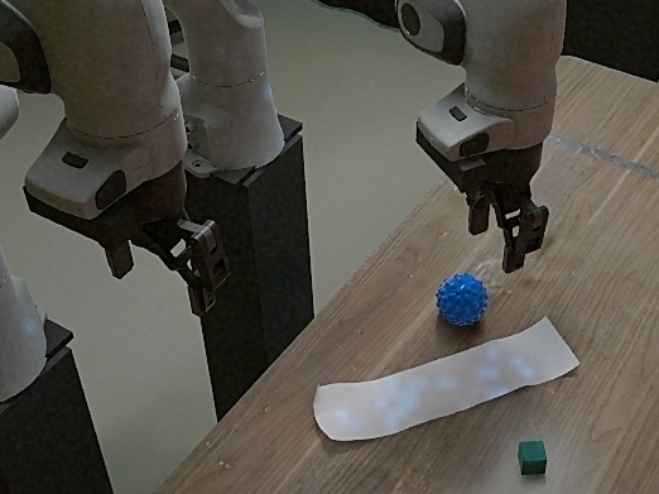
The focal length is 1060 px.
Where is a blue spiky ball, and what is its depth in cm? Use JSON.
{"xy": [462, 298], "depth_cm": 127.7}
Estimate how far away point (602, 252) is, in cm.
141.1
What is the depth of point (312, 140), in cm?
303.0
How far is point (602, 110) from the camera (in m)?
1.65
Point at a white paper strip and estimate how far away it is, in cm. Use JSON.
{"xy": [501, 369], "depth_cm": 125.8}
